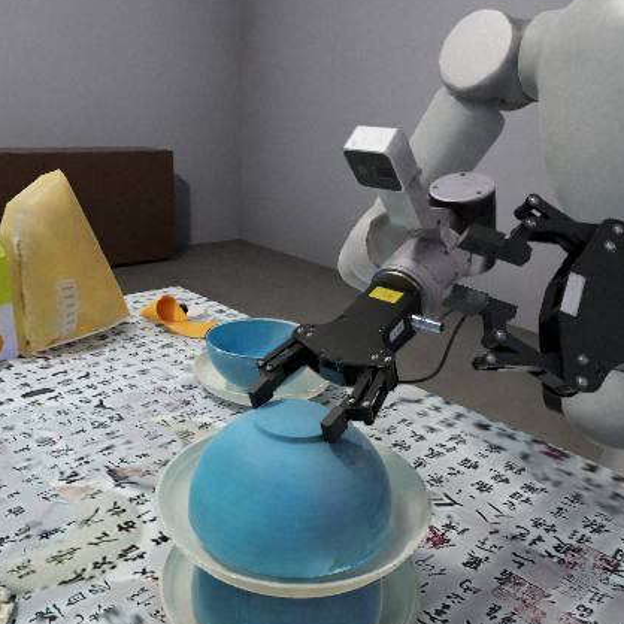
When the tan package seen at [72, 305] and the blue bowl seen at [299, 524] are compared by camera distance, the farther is the tan package.
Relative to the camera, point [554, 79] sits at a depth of 669 millimetres.
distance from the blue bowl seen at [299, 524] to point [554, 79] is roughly 543 millimetres
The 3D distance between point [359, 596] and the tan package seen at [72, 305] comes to 664 millimetres.
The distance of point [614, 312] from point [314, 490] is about 203 millimetres.
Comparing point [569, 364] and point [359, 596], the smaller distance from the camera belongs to point [569, 364].
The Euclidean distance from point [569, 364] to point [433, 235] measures 246 millimetres.
